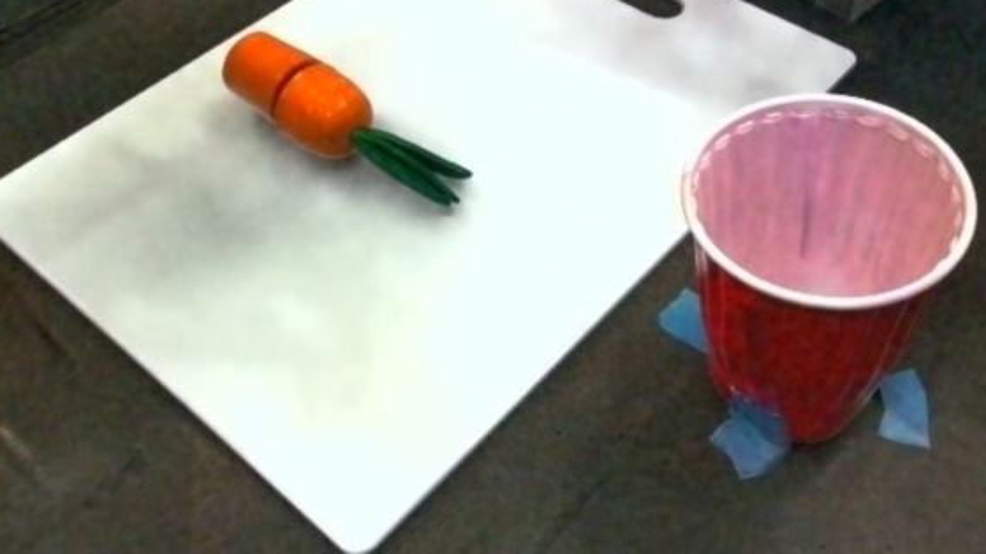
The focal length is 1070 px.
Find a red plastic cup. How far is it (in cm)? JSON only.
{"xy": [833, 269], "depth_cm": 43.8}
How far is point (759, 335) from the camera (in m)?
0.359
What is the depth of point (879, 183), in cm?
40.3
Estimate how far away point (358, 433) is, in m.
0.418
